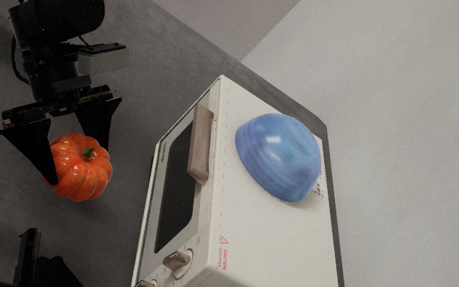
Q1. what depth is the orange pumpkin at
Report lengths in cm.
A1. 74.1cm.

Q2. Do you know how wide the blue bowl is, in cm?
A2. 12.5cm.

